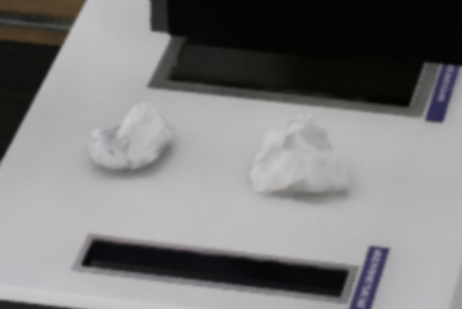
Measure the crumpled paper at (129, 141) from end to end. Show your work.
Real size ≈ 10.3 cm
Edge pixels: (95, 162), (166, 120)
Apparent size = √((166 − 95)² + (162 − 120)²) = 82 px
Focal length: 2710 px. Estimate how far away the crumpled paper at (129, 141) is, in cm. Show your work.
Depth = focal length × real size / apparent size = 2710 × 10.3 / 82 = 340.4 cm
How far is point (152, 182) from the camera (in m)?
3.240
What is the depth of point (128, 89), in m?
3.401
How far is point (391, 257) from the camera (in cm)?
312.4
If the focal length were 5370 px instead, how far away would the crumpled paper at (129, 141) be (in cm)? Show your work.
Depth = focal length × real size / apparent size = 5370 × 10.3 / 82 = 674.5 cm
